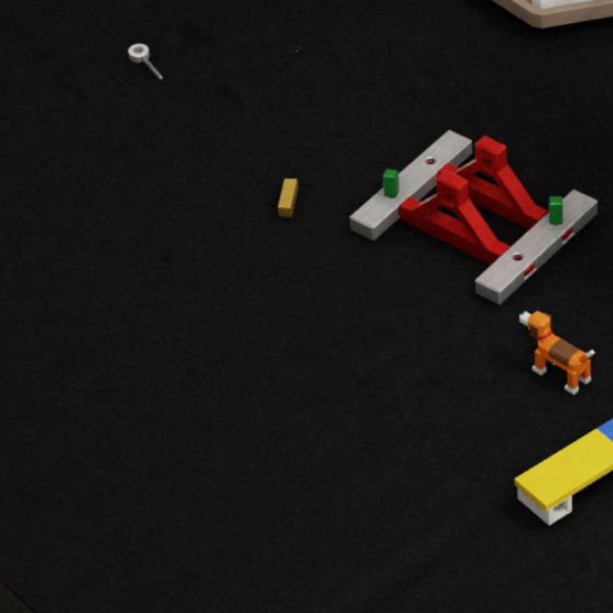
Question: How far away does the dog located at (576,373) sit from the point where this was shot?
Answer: I'd estimate 5.6 ft.

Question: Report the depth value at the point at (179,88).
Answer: That's 6.3 ft.

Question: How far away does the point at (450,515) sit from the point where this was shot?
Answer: I'd say 5.4 ft.

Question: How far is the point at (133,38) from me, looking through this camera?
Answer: Roughly 6.4 ft from the viewpoint.

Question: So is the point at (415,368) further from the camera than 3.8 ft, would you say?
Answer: Yes

